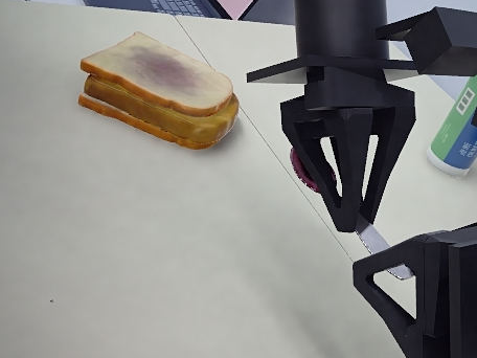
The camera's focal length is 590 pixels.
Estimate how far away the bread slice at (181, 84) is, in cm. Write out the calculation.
Real span ≈ 14.1 cm
Edges: (106, 49), (226, 105)
Apparent span = √((226 - 106)² + (105 - 49)²) = 132 px
Distance from the camera = focal length · real span / apparent span = 590 · 14.1 / 132 = 63.0 cm
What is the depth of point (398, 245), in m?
0.291
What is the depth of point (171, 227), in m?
0.517
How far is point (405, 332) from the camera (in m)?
0.293
